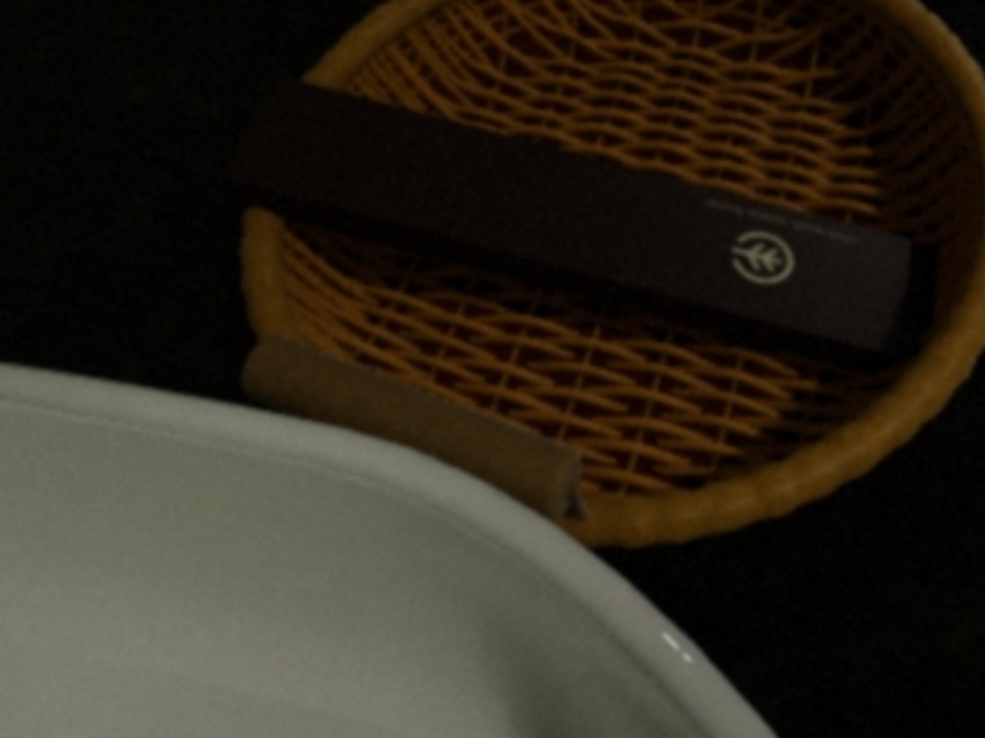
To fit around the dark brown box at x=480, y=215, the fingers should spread 0.04m.
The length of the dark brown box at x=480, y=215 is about 0.19m.
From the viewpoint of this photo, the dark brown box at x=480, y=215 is 0.23m away.
